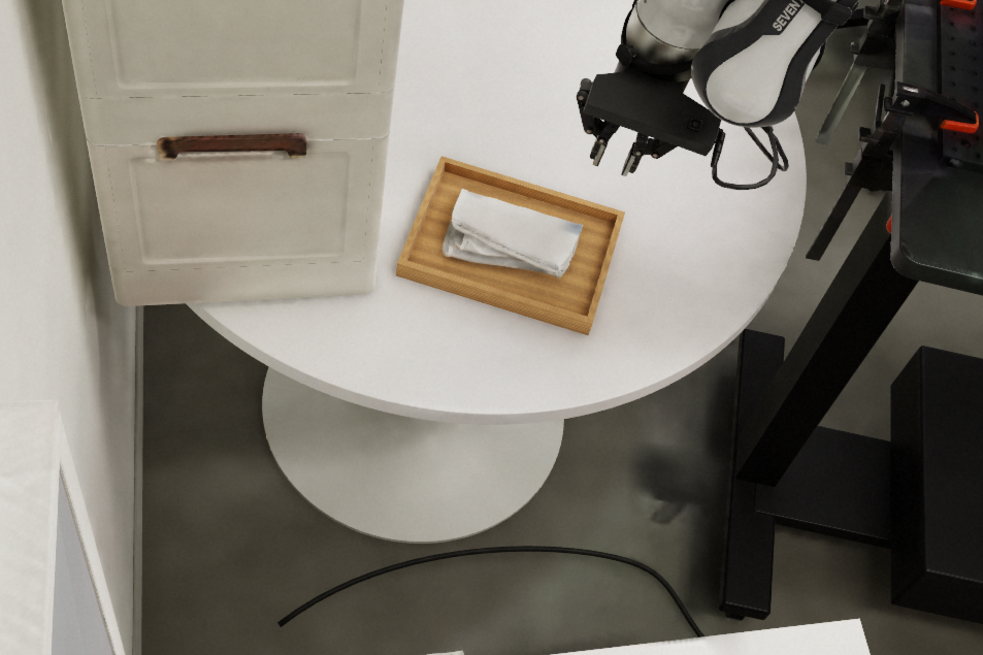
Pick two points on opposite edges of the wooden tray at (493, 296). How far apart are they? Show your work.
Real size ≈ 23.9 cm
Endpoints: (397, 266), (590, 327)
Apparent size = √((590 − 397)² + (327 − 266)²) = 202 px
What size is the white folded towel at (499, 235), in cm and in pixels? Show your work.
Real size ≈ 15.0 cm
Endpoints: (450, 221), (571, 257)
Apparent size = √((571 − 450)² + (257 − 221)²) = 126 px
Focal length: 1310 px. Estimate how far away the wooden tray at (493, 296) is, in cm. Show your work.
Distance = focal length × real size ÷ apparent size = 1310 × 23.9 ÷ 202 = 155.0 cm
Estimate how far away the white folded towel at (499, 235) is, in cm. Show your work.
Distance = focal length × real size ÷ apparent size = 1310 × 15.0 ÷ 126 = 156.0 cm
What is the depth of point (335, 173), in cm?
135.3
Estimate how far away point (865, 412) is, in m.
2.453
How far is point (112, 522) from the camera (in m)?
1.731
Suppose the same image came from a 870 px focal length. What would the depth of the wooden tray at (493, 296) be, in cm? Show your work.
Distance = focal length × real size ÷ apparent size = 870 × 23.9 ÷ 202 = 102.9 cm
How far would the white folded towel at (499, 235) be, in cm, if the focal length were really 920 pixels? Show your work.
Distance = focal length × real size ÷ apparent size = 920 × 15.0 ÷ 126 = 109.5 cm
